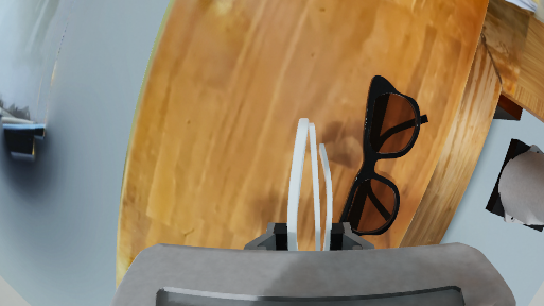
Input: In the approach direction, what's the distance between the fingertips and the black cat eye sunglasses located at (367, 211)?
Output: 63 millimeters.
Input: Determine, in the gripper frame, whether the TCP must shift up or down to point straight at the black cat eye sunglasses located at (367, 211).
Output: Down.
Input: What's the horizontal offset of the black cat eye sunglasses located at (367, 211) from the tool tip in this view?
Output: 58 millimeters to the right.
